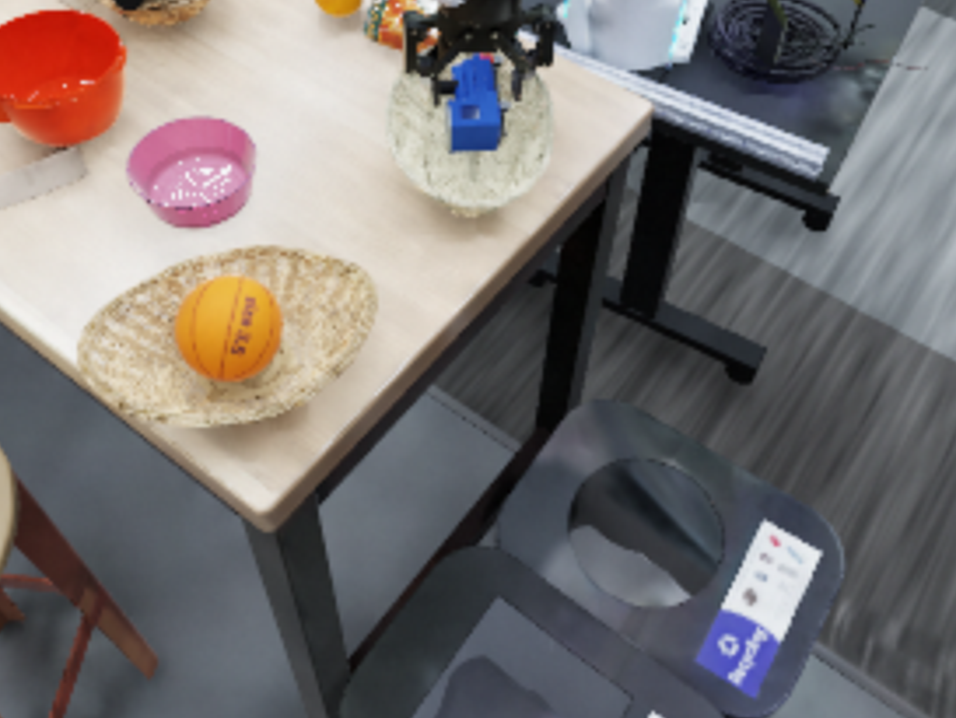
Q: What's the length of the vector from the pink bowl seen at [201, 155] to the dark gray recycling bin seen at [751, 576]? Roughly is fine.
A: 0.8 meters
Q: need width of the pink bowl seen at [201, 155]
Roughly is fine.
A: 0.1 meters
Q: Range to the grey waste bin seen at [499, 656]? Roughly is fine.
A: 1.5 meters
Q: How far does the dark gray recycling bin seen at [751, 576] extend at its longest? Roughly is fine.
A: 0.4 meters
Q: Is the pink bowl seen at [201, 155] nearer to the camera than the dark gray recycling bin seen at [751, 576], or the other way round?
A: the pink bowl
